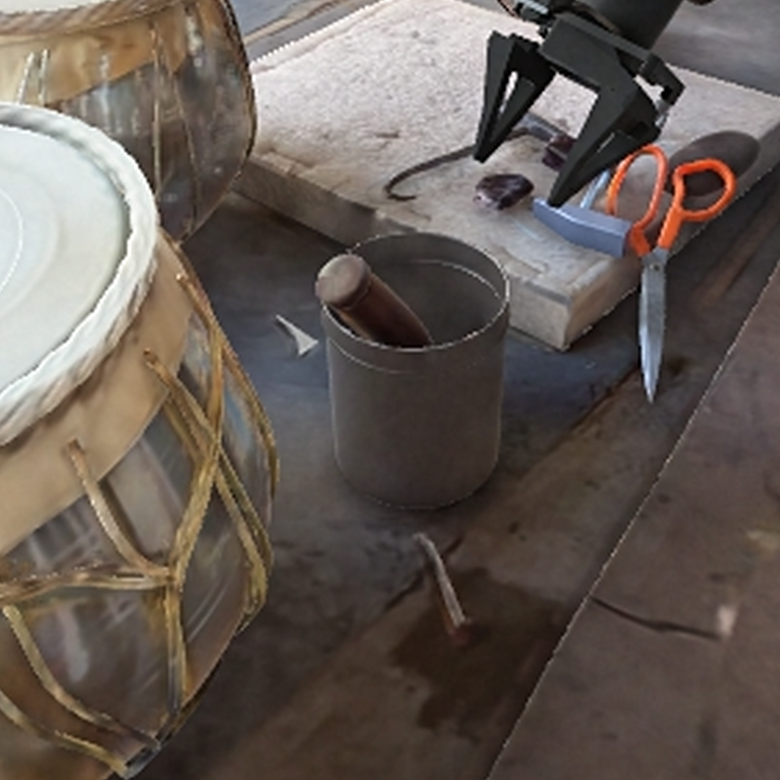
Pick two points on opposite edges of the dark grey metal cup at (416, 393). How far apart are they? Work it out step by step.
Physical size: about 19.1 cm
Opposite edges: (416, 233), (416, 508)
Apparent size = 508 - 233 = 275 px
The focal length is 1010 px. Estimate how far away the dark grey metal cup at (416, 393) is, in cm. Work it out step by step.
Depth = focal length * physical size / apparent size = 1010 * 19.1 / 275 = 70.1 cm
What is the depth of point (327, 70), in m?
1.108
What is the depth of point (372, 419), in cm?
65.9
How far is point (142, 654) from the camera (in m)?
0.430
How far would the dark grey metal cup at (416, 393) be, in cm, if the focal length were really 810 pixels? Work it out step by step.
Depth = focal length * physical size / apparent size = 810 * 19.1 / 275 = 56.3 cm
